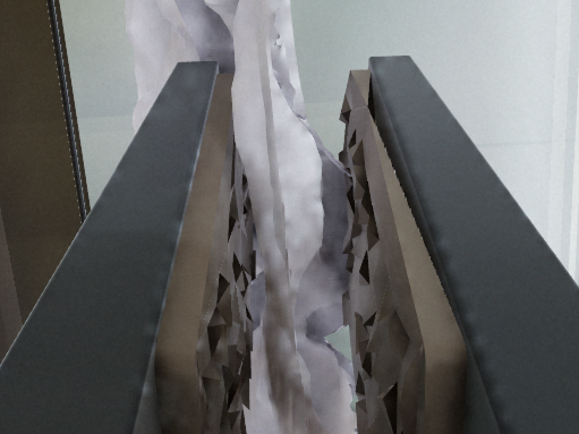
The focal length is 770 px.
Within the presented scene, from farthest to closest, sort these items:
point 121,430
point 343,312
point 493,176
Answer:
point 343,312 > point 493,176 > point 121,430

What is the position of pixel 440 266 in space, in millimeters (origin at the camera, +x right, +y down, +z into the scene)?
(8, 3, 43)

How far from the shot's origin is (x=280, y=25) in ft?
0.231

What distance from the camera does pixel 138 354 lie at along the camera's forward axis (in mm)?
35

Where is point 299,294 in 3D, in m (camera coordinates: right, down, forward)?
(0.001, 0.008, 0.076)

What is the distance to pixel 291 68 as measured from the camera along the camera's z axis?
0.238 feet

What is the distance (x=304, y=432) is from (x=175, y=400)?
28mm

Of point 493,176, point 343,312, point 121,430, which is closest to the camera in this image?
point 121,430

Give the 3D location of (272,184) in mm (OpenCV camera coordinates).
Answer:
(-1, -2, 53)

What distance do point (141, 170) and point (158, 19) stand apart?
0.226 feet

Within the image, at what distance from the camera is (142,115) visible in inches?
4.44

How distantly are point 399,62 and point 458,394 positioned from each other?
0.143ft

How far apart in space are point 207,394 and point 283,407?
1.05 inches

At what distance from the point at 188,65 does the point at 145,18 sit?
1.84 inches

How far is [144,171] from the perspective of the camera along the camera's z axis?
5.3 centimetres

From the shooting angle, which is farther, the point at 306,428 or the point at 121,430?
the point at 306,428

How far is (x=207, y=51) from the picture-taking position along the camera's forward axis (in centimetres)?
7.7

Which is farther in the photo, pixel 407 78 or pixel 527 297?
pixel 407 78

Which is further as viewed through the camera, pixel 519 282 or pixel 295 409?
pixel 295 409

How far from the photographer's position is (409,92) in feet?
0.218

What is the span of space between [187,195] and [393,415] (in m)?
0.019

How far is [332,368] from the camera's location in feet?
0.255

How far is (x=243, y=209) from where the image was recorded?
0.221 ft
